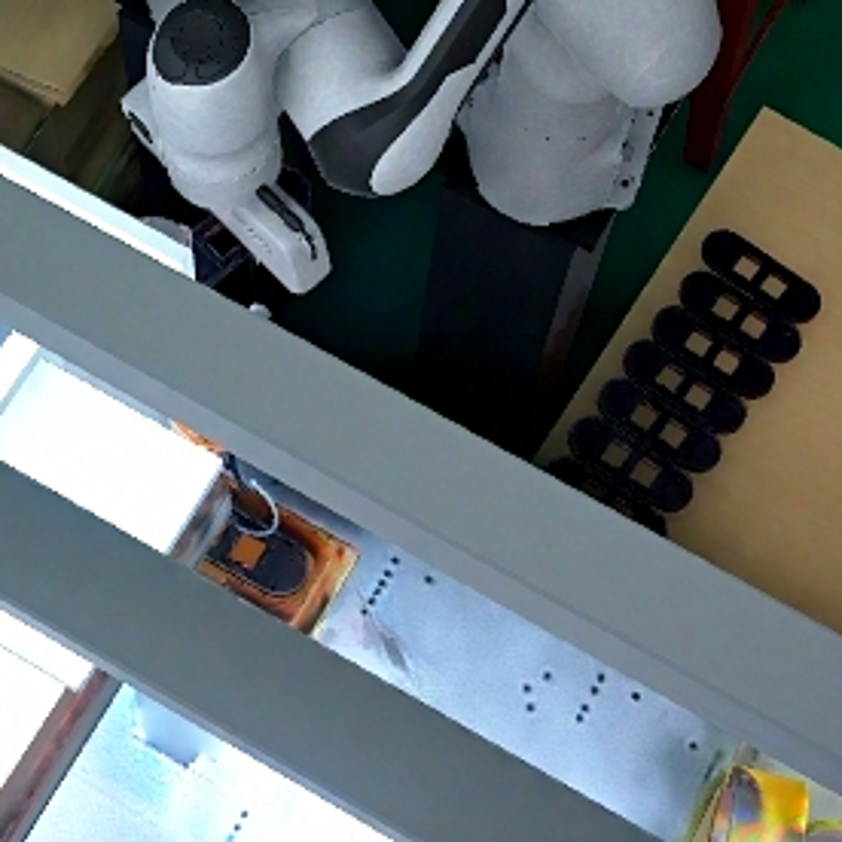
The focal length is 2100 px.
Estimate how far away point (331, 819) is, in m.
1.653
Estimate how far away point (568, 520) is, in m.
0.764
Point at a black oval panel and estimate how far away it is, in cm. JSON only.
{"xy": [770, 346], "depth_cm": 216.4}
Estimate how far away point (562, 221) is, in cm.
194.2
